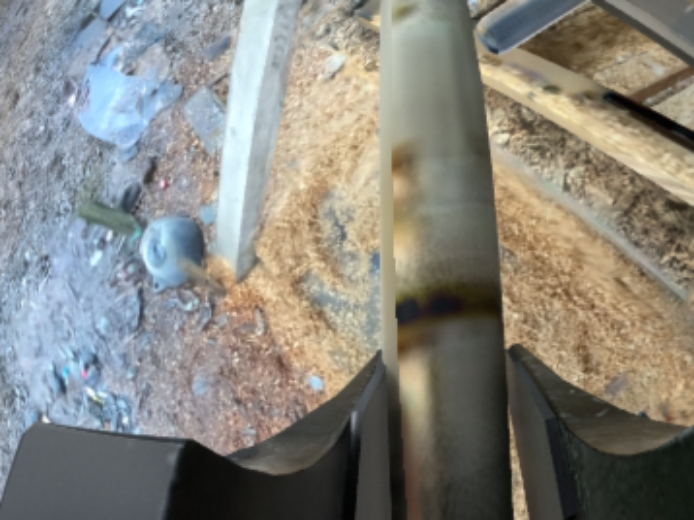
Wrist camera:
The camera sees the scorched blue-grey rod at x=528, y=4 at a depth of 0.320 m.
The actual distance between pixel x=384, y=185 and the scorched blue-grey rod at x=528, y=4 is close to 0.277 m.
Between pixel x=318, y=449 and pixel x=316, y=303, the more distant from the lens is pixel x=316, y=303.
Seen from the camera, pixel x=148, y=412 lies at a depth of 1.514 m.
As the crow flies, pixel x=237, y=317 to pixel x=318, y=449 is 1.369 m.
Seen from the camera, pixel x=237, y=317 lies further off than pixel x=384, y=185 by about 1.265 m.
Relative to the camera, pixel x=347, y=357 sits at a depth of 1.134 m.
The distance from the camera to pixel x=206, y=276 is 1.493 m.
